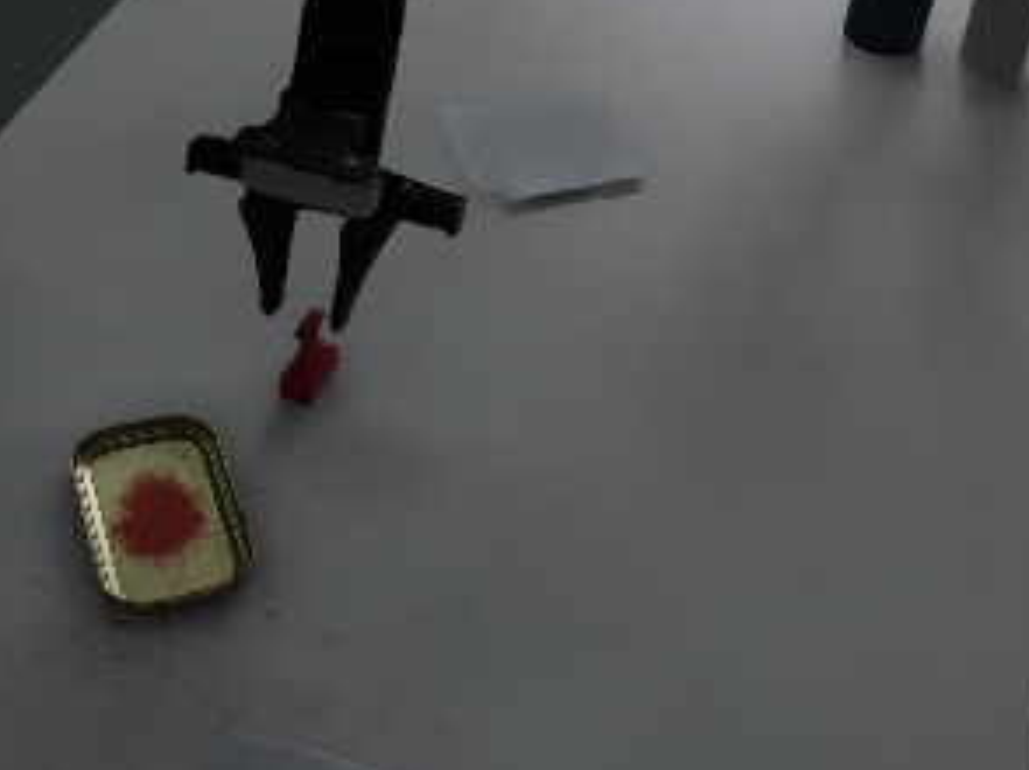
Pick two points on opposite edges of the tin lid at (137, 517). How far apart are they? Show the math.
Physical size ≈ 8.7 cm
Endpoints: (84, 531), (237, 492)
Size in pixels = √((237 - 84)² + (531 - 492)²) = 158 px
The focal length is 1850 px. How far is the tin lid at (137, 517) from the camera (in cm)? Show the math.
Distance from the camera = focal length × physical size / size in pixels = 1850 × 8.7 / 158 = 101.9 cm
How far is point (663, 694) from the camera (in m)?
0.975
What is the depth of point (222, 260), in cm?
121.1
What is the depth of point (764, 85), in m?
1.415
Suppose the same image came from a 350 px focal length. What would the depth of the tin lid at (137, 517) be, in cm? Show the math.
Distance from the camera = focal length × physical size / size in pixels = 350 × 8.7 / 158 = 19.3 cm
